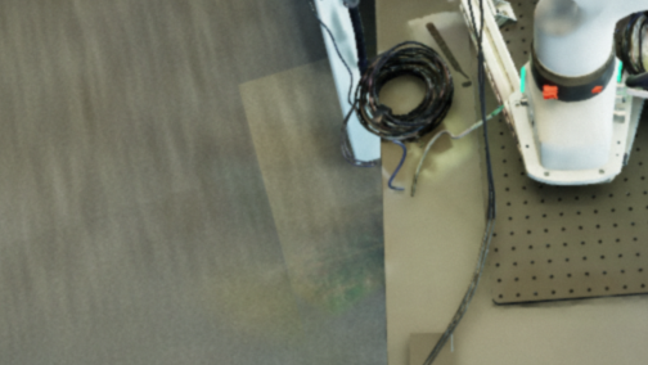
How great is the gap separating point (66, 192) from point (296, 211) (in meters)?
0.572

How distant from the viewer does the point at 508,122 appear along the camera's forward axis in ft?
6.106

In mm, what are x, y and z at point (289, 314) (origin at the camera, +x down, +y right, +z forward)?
(289, -75, 2593)

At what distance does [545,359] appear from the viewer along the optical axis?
1.688 meters

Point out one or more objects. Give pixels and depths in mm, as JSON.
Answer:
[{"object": "white rounded equipment", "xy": [647, 82], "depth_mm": 1743}, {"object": "black cable coil", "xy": [410, 126], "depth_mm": 1880}]

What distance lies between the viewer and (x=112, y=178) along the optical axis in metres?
2.843

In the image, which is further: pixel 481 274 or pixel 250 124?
pixel 250 124

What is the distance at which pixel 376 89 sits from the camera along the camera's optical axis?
193.7 centimetres

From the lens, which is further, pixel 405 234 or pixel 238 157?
pixel 238 157

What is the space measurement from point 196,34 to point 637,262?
5.234 feet

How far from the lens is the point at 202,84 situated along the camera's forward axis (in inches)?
115.78

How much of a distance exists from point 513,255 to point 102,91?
1516mm

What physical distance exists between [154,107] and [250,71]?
0.827ft

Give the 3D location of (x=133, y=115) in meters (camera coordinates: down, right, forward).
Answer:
(-0.167, -0.473, 2.926)

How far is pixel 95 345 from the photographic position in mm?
2628

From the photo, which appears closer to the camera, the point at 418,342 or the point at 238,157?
the point at 418,342

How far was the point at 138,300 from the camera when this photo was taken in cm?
266.8

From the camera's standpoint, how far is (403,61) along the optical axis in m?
1.953
